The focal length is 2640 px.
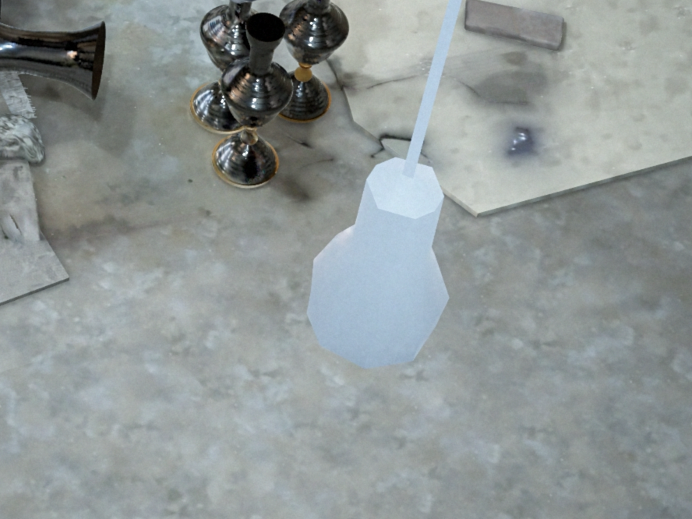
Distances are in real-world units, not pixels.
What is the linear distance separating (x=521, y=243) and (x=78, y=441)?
2.619ft

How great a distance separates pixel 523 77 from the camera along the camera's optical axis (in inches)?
170.56

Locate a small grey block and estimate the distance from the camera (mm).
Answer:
(506,22), 4377 mm

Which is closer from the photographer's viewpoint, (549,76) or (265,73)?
(265,73)

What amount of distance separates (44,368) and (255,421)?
31.7cm

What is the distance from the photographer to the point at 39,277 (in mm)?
3941

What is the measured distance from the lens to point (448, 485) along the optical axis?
383.7 centimetres

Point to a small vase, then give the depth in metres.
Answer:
(258, 84), 3.959 metres

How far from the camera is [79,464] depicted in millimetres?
3764

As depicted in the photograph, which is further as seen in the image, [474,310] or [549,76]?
[549,76]

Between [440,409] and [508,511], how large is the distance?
0.19 metres

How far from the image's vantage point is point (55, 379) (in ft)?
12.62

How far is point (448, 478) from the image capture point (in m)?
3.85

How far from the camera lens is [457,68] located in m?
4.32

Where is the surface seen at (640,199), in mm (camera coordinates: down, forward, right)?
(-96, 4225, 471)

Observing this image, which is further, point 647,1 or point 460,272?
point 647,1

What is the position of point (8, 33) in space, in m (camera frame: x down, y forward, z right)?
(-0.344, 4.010, -0.513)

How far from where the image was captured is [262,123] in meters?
4.01

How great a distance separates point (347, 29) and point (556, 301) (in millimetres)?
530
